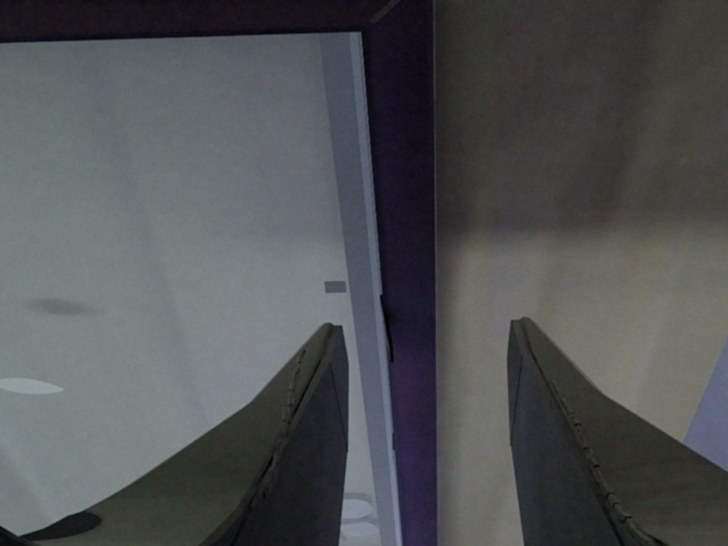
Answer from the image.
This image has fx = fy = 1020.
### How far does the hand have to reach forward to get level with the point at 418,225?
0.3 in

### Is the gripper going to be short of the point at 593,258 even after moving 0.71 in in the direction it points? True or false?
true

### How far forward is the point at 662,114, measured from the fingertips along where the gripper points?
1.3 in

### How far left or right of the fingertips is the point at 662,114?
right: 1.5 in

### How far must I translate sideways so my jaws align with the point at 593,258?
right: 1.2 in

